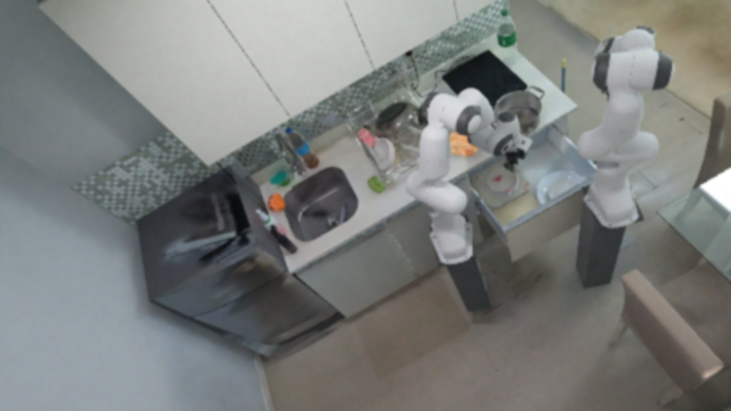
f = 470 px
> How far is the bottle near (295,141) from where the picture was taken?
2.31 m
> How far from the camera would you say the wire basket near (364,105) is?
2.21 m
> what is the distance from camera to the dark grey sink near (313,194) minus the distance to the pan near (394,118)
0.35 m
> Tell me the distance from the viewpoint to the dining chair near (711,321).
1.89 m
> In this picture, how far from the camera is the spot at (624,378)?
2.31 m
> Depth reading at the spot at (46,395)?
1.50 m
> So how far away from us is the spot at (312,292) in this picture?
2.50 m
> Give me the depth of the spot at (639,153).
1.54 m
